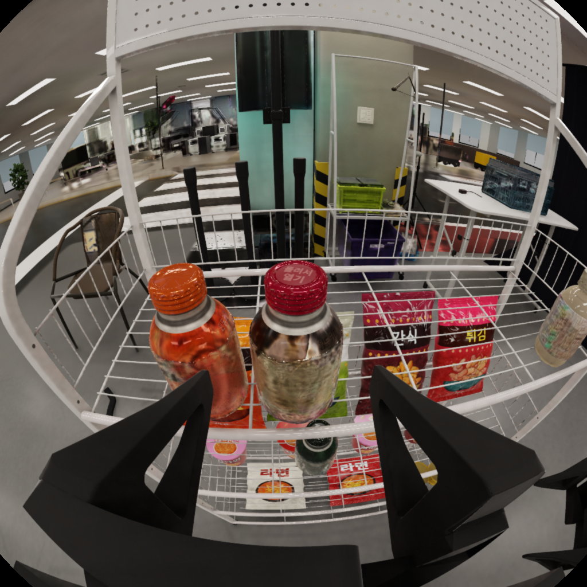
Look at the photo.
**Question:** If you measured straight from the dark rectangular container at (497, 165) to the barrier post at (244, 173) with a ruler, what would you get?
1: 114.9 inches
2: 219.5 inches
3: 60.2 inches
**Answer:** 3

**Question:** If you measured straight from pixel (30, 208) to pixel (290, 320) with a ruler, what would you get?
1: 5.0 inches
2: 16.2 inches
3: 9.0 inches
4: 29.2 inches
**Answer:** 3

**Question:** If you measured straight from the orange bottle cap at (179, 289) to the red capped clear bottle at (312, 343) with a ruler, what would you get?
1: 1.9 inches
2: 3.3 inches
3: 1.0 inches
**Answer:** 2

